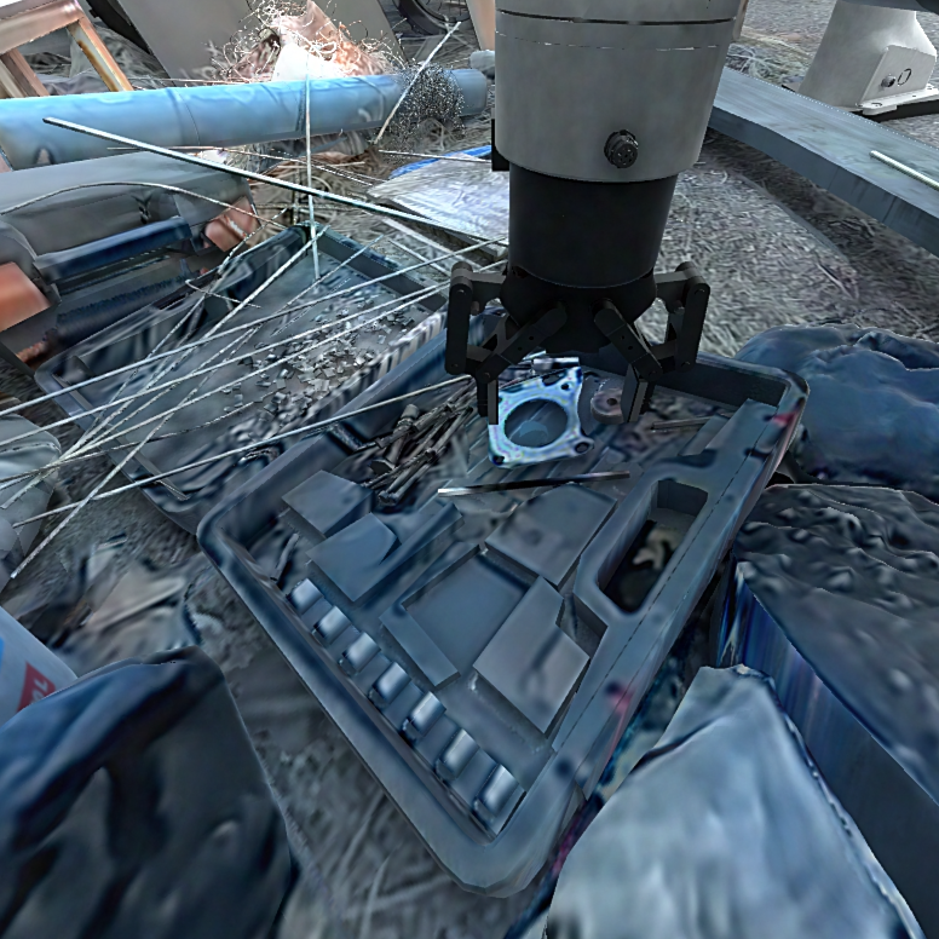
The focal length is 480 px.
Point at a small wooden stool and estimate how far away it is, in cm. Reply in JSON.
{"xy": [36, 11], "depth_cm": 60.9}
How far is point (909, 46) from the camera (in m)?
0.752
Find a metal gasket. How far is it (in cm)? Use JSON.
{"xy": [534, 390], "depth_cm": 38.4}
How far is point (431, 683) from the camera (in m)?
0.250
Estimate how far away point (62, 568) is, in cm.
37.0
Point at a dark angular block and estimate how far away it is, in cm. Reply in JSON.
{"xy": [839, 599], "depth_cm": 21.5}
